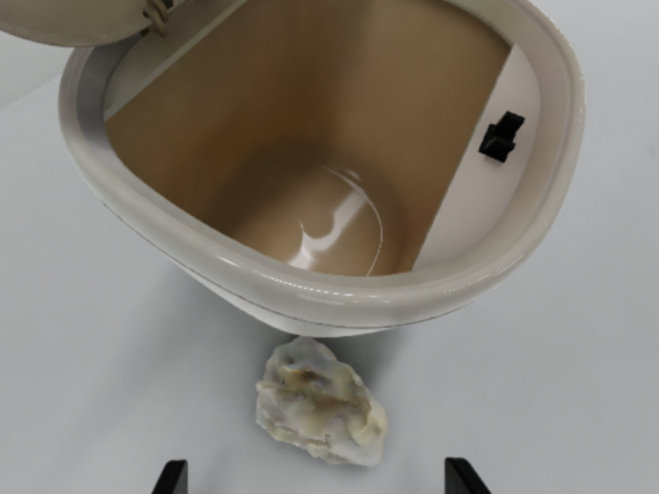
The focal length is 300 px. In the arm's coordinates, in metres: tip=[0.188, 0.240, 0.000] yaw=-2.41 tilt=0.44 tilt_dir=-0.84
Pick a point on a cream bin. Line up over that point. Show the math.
Cream bin: pixel (211, 128)
Going straight down, the gripper lands at: (309, 438)
Offset right in the image: about -0.053 m
Offset up in the image: about 0.147 m
Image right, in the arm's axes = (cos(yaw), sin(yaw)) = (cos(-2.41), sin(-2.41)) = (-0.744, -0.668)
Image up, in the arm's axes = (-sin(yaw), cos(yaw)) = (0.668, -0.744)
Move = offset right * image right + offset up * image up = -0.053 * (-0.744, -0.668) + 0.147 * (0.668, -0.744) = (0.138, -0.074) m
Target = tip + move = (0.188, 0.240) + (0.138, -0.074) = (0.326, 0.166) m
Length of the move = sqrt(0.138^2 + (-0.074)^2) = 0.157 m
Lined up before the move (within 0.02 m)? 0.157 >= 0.02, so no
